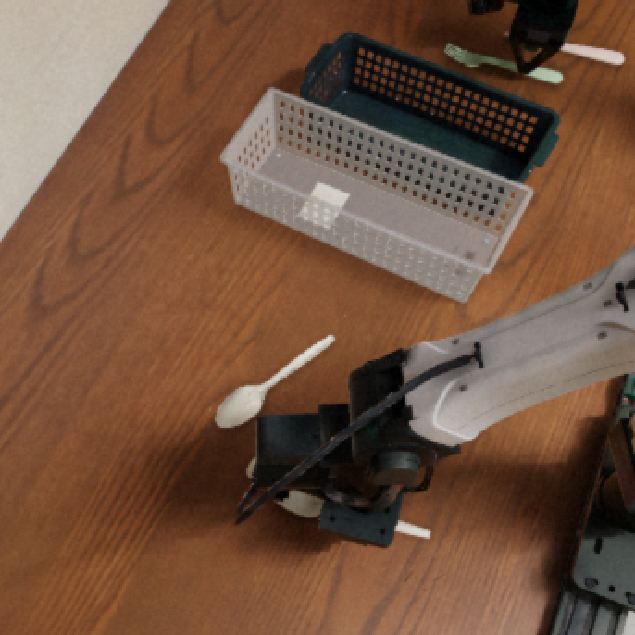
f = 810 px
The distance from the dark plastic container at (434,134) to the translucent plastic container at (423,234) is 16cm.
The width of the translucent plastic container at (423,234) is about 14cm.
The width across the dark plastic container at (434,134) works out to 10cm.
In the real world, the longest dimension of the dark plastic container at (434,134) is about 31cm.
The true length of the translucent plastic container at (423,234), not its pixel size, is 35cm.
